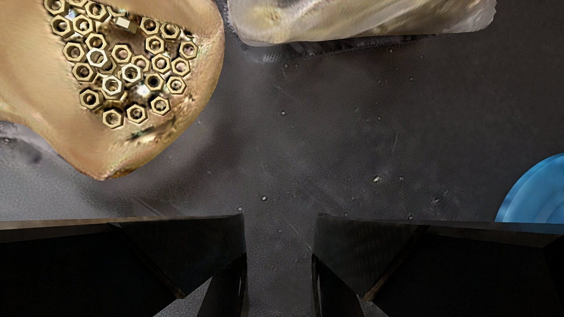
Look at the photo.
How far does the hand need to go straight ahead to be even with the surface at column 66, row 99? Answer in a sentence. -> Depth-wise, along the approach, the surface at column 66, row 99 lies in front of the fingers by 59mm.
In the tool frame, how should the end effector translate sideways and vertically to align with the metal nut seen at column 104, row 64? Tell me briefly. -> You'd move 75mm left and 50mm up.
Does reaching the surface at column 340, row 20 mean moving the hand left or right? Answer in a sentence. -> In the photo, the surface at column 340, row 20 is found to the right of the gripper.
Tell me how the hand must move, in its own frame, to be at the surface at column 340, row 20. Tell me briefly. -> The gripper should go 26mm right, 68mm up and 64mm forward.
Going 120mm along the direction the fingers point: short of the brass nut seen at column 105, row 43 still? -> No.
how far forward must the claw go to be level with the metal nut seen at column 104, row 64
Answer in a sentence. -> The forward distance from the fingertips along the gripper's pointing direction to the metal nut seen at column 104, row 64 is 61mm.
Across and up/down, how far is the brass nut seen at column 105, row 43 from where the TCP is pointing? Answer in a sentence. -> The planar move that aligns the end effector with the brass nut seen at column 105, row 43 is 76mm left and 59mm up.
